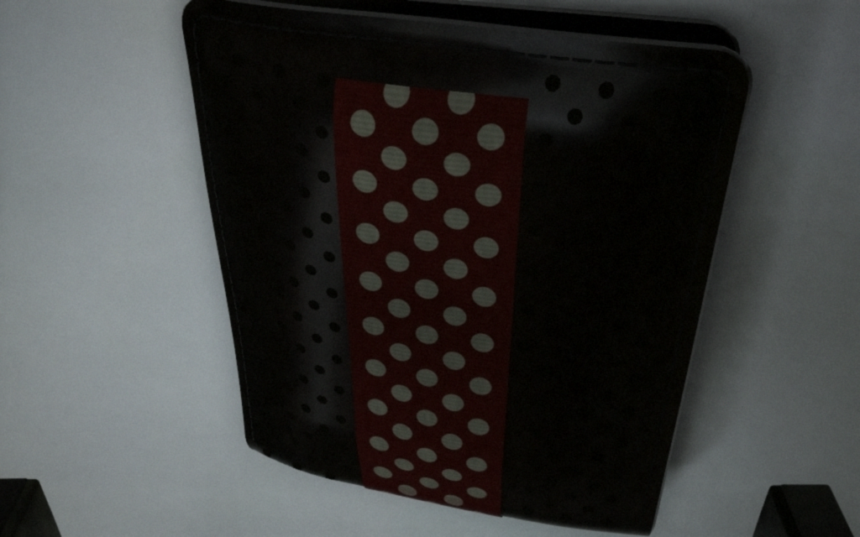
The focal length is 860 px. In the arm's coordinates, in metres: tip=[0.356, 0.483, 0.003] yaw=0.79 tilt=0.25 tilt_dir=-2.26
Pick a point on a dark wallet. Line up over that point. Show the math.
Dark wallet: pixel (418, 232)
Where the gripper would land: (465, 289)
Offset right in the image ≈ -0.008 m
Offset up in the image ≈ 0.011 m
Image right, in the arm's axes = (cos(yaw), sin(yaw)) = (cos(0.79), sin(0.79)) = (0.704, 0.710)
Image up, in the arm's axes = (-sin(yaw), cos(yaw)) = (-0.710, 0.704)
Move = offset right × image right + offset up × image up = -0.008 × (0.704, 0.710) + 0.011 × (-0.710, 0.704) = (-0.013, 0.002) m
Target = tip + move = (0.356, 0.483) + (-0.013, 0.002) = (0.343, 0.485) m
Distance to move = √((-0.013)² + 0.002²) = 0.013 m
Lined up already (within 0.02 m)? 0.013 < 0.02, so yes
